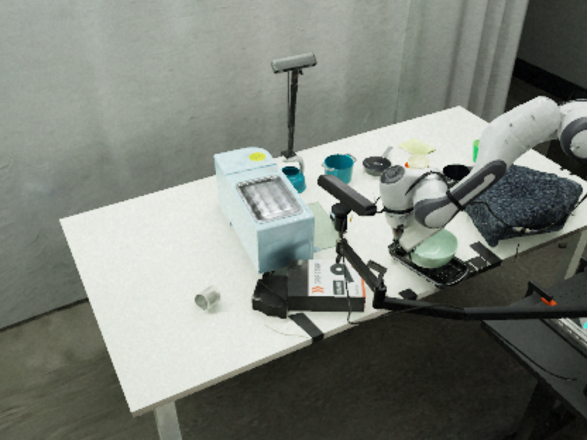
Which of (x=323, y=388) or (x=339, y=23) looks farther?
(x=339, y=23)

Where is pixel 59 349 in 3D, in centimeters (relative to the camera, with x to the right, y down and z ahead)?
(-103.9, 57.5, 259.4)

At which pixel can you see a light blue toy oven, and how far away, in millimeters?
(241, 198), 1844 millimeters

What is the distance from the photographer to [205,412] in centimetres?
234.3

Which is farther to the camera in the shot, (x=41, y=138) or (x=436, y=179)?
(x=41, y=138)

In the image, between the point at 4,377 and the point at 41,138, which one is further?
the point at 4,377

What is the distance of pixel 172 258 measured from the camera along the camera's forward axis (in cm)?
192.9

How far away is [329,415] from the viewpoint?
2339 mm

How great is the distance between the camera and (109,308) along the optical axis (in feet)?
5.746

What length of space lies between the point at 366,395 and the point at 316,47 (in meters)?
1.525

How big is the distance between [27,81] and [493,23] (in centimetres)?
227.5

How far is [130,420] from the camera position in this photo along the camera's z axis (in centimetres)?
230.9

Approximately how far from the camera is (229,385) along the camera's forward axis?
2447 millimetres

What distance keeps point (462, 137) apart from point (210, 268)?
128.9 centimetres

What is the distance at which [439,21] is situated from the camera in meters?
2.919

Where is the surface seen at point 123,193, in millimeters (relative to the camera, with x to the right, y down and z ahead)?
(-756, -115, 2612)

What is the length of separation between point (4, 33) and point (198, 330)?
4.112ft

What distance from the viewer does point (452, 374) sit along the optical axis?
2.502 metres
